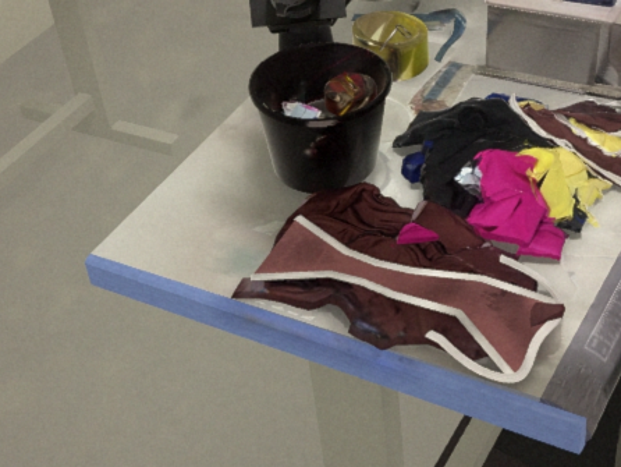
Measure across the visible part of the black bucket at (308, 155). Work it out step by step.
True span: about 13.7 cm
Edges: (263, 130), (385, 99)
Span in pixels = sqrt((385 - 263)^2 + (130 - 99)^2) = 126 px
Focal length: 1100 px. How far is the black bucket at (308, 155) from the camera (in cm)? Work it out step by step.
Distance = focal length * true span / span in pixels = 1100 * 13.7 / 126 = 119.6 cm
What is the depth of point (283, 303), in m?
1.094
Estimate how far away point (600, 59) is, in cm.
126.2
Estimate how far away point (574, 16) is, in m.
1.246
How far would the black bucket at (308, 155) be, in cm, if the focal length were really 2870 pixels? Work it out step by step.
Distance = focal length * true span / span in pixels = 2870 * 13.7 / 126 = 312.1 cm
